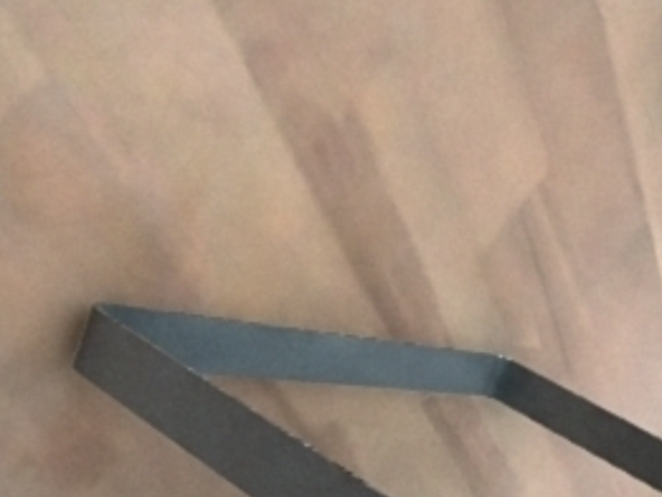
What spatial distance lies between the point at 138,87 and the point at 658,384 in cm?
37.2

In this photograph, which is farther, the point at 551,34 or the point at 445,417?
the point at 445,417

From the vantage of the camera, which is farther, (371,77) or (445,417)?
(445,417)

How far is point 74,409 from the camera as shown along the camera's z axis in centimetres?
31.6

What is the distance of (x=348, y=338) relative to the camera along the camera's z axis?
0.387 metres

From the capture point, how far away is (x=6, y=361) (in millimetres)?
295

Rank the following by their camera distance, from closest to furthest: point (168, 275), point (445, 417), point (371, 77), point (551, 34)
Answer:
1. point (168, 275)
2. point (371, 77)
3. point (551, 34)
4. point (445, 417)

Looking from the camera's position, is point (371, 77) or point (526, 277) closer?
point (371, 77)

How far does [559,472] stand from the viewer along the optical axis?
0.539 m

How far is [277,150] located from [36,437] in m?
0.103

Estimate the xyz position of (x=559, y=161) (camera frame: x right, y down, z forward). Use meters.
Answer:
(0.086, -0.033, 0.446)

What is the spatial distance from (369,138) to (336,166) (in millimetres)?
15

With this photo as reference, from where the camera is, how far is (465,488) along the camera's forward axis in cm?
48.2

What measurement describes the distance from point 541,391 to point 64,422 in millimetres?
205

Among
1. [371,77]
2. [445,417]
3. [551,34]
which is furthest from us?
[445,417]

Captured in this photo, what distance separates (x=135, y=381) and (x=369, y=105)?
11.9 cm

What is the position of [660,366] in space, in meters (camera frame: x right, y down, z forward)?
(0.162, 0.058, 0.578)

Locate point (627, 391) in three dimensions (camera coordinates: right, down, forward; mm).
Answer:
(142, 68, 561)

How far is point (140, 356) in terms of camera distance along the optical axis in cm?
28.7

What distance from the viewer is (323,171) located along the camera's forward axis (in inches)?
13.94

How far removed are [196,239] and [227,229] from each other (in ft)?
0.036

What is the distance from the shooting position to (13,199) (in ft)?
0.921

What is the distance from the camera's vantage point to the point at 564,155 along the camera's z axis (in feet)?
1.467
